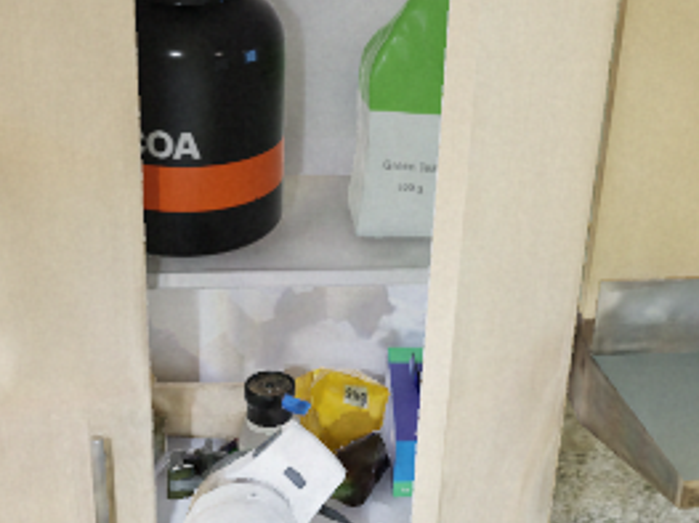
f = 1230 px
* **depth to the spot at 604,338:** 1199 mm
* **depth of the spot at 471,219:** 753 mm
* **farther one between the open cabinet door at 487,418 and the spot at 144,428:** the spot at 144,428
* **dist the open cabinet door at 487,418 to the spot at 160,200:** 425 mm
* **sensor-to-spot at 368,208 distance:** 1263 mm
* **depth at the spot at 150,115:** 1152 mm
